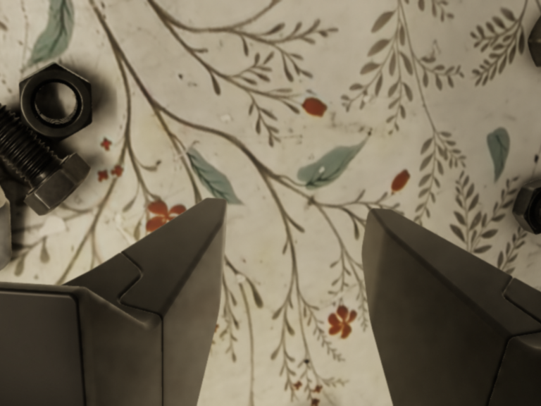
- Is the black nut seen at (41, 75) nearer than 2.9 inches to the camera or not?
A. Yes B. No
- B
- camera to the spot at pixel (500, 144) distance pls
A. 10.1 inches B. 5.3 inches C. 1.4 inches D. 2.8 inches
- A
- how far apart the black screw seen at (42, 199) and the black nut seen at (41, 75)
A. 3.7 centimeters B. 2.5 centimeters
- A
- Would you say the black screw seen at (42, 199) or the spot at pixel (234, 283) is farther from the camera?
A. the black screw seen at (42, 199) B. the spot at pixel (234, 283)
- B
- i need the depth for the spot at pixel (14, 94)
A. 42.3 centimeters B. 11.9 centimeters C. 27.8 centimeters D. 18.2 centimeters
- D
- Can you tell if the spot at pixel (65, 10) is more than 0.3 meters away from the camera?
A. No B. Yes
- A
